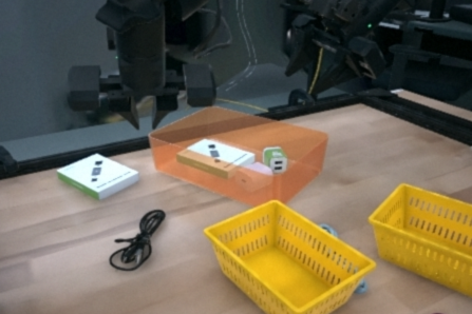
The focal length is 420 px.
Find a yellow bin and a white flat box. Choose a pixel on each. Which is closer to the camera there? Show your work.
Yellow bin: at (259, 278), depth ≈ 40.0 cm
White flat box: at (81, 176), depth ≈ 67.6 cm
Compare the depths: 40.0 < 67.6
Closer to the camera: yellow bin
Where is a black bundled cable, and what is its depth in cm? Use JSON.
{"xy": [145, 233], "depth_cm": 54.7}
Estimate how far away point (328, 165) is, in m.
0.73
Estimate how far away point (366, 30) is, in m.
0.65
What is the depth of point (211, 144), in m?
0.77
